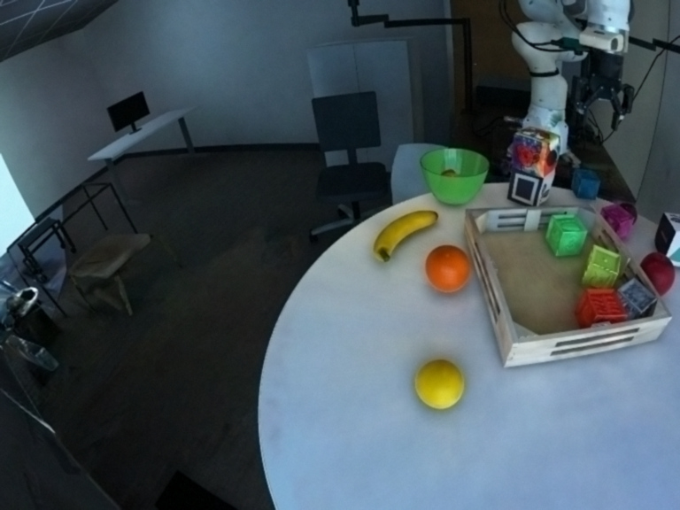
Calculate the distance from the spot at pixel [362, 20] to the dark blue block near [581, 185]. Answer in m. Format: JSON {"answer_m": 0.657}
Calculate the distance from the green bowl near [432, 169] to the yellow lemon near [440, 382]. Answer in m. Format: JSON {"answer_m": 0.536}
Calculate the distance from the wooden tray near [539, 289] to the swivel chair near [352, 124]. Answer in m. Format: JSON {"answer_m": 1.914}
